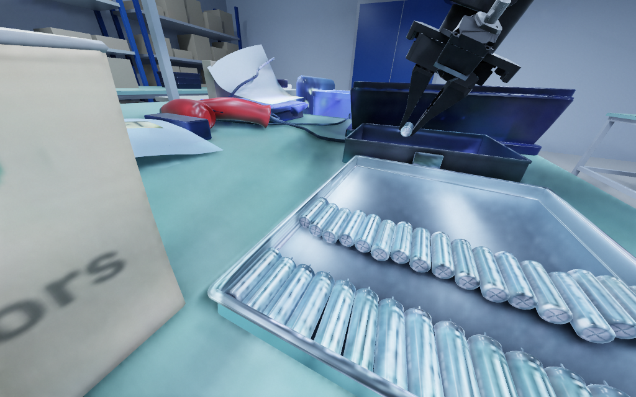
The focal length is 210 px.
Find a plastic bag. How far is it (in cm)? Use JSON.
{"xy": [158, 139], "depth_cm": 32.1}
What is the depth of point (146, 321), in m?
0.103
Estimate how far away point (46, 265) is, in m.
0.066
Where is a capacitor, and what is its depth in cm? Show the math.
Position in the image: (387, 365)
Edge pixels: (386, 298), (391, 381)
Apparent size = √((391 − 386)² + (381 − 298)²) = 83 px
Actual size ≈ 3.7 cm
Distance from the camera = focal length × actual size ÷ apparent size = 210 × 3.7 ÷ 83 = 9.4 cm
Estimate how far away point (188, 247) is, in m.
0.164
